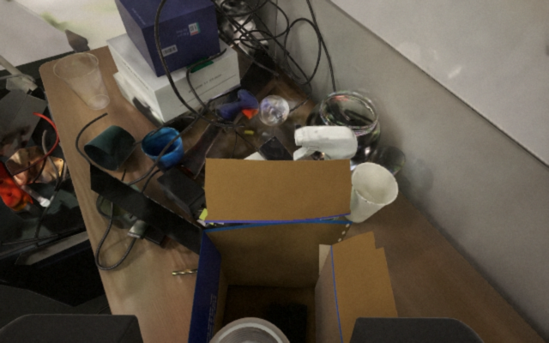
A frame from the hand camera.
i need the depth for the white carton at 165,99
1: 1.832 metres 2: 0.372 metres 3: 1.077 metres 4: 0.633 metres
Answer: 4
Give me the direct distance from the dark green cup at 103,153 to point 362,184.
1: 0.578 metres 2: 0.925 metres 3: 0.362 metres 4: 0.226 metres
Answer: 1
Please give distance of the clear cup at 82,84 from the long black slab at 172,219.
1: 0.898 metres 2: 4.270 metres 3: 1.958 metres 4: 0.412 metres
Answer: 4
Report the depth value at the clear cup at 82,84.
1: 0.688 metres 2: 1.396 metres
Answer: 1
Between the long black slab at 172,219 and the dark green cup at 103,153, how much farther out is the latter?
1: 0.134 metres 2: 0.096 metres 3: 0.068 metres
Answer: 1
